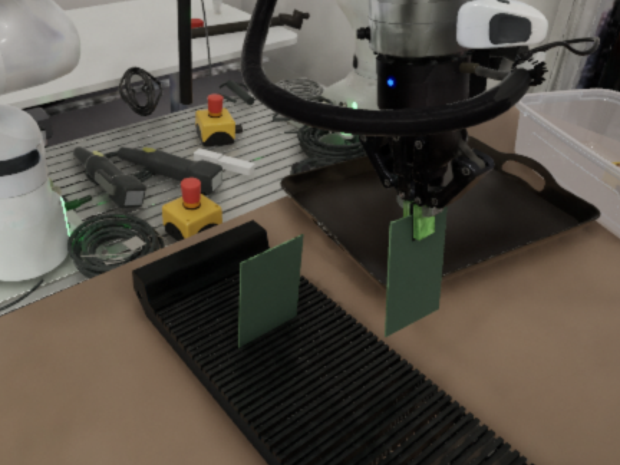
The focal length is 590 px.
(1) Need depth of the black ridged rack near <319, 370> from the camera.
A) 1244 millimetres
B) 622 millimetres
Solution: B
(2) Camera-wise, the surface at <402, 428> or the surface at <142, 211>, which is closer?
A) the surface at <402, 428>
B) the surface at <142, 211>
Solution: A
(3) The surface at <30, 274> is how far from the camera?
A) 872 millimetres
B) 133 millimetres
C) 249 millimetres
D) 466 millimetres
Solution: A
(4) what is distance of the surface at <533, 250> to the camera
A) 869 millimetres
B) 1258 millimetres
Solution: A
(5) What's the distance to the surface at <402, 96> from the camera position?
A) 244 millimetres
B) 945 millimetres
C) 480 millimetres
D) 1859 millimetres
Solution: C
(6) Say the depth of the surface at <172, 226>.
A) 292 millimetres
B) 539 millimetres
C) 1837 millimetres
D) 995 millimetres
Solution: D
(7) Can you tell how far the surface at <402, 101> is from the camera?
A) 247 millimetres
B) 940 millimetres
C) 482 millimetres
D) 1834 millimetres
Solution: C
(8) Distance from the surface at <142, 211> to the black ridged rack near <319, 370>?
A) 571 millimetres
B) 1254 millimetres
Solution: A
